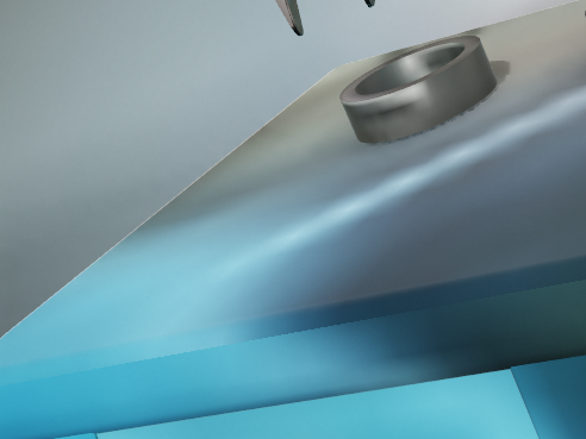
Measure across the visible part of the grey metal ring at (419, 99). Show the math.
Actual size ≈ 5.2 cm
Opposite edges: (349, 120), (488, 59)
Size in the image = √((488 − 349)² + (120 − 59)²) = 152 px
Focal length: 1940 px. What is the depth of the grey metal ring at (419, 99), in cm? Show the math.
Depth = focal length × actual size ÷ size in the image = 1940 × 5.2 ÷ 152 = 66.4 cm
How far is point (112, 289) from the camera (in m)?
0.62
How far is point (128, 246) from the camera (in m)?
0.66
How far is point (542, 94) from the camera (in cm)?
63.3
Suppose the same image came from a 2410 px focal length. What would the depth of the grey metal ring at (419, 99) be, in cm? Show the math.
Depth = focal length × actual size ÷ size in the image = 2410 × 5.2 ÷ 152 = 82.4 cm
